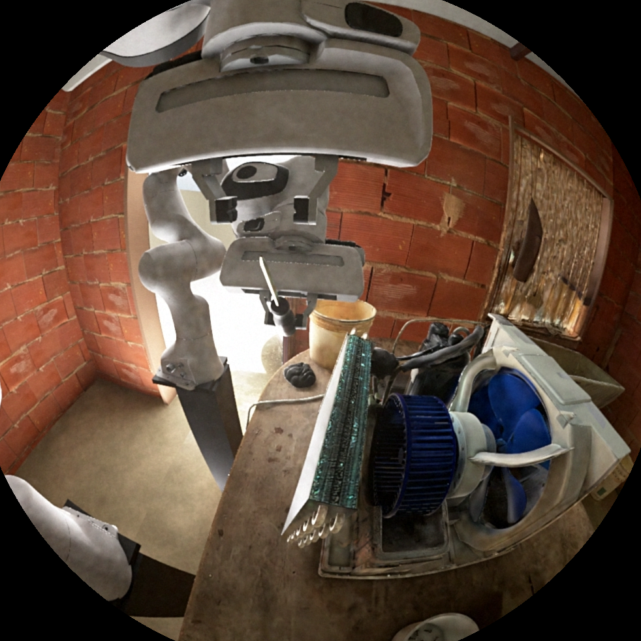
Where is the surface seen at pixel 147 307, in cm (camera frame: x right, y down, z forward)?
(-105.2, -8.5, 118.9)

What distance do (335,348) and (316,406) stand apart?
0.610ft

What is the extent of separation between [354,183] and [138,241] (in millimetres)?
1177

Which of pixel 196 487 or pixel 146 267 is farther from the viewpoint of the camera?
pixel 196 487

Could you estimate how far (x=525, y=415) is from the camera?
0.727 feet

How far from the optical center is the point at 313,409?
1.909 feet

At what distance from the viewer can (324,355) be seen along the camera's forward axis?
2.379ft

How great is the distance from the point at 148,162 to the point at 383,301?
40.64 inches

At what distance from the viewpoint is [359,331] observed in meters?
0.68

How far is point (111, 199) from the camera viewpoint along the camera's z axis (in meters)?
0.86

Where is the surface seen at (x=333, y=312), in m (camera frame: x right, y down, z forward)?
(0.045, -0.027, 0.852)

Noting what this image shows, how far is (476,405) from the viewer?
372 mm

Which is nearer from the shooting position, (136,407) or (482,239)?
(482,239)

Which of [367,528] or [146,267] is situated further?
[146,267]

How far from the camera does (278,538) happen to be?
27.7 centimetres

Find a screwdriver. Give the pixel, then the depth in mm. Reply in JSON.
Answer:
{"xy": [286, 315], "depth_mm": 270}

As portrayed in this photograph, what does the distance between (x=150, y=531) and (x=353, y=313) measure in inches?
55.66

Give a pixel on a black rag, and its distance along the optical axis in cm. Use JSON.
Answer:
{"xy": [299, 377], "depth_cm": 66.1}

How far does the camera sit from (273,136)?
4.07 inches
